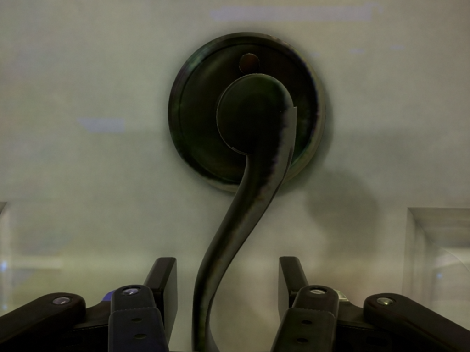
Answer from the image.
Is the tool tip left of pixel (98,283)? No.
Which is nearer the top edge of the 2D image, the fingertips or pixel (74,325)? The fingertips.
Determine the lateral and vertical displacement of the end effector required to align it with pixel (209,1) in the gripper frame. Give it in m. Left: 0.008 metres, then up: 0.111 metres.
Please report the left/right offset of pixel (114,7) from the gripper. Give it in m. Left: 0.047 metres.
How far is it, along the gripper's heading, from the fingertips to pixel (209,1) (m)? 0.025 metres.
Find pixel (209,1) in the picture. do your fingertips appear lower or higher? Lower.
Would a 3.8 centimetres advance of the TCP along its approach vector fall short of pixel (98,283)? No.
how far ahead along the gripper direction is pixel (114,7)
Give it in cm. 2.5 centimetres.
